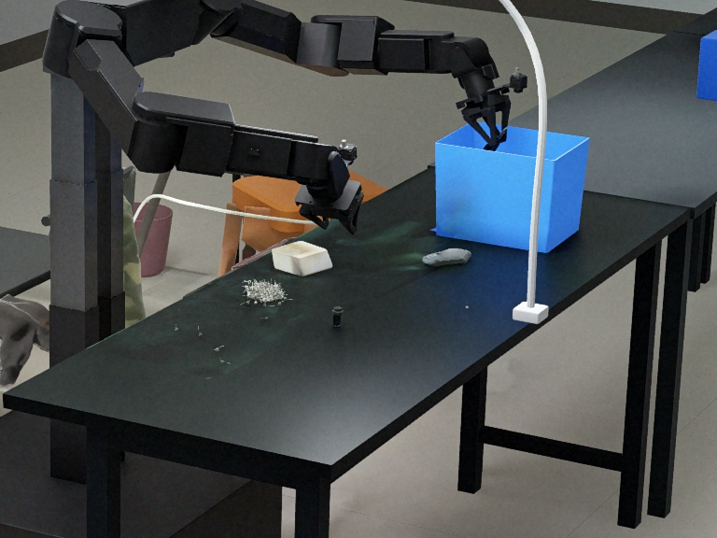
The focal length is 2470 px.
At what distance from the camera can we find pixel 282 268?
4.546 meters

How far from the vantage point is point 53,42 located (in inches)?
168.71

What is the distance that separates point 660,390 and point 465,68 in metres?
0.899

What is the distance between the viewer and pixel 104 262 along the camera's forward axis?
4703 mm

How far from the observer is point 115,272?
4.717 metres

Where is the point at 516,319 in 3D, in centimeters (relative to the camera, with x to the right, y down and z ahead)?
(27.7, 8.9, 432.5)

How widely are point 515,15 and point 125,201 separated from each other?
4.464 ft

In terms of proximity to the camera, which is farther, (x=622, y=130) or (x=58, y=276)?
(x=622, y=130)

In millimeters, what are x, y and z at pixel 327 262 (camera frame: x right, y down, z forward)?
(-58, -11, 4566)

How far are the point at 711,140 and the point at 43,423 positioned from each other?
64.79 inches

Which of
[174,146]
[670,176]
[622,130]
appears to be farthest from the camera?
[622,130]

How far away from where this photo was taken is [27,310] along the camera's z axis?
16.704ft

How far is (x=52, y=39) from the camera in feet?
14.064

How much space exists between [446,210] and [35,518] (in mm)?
978

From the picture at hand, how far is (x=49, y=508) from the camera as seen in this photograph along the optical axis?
15.181 feet

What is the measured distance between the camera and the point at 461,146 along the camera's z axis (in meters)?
4.859

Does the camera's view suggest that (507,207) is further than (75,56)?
Yes
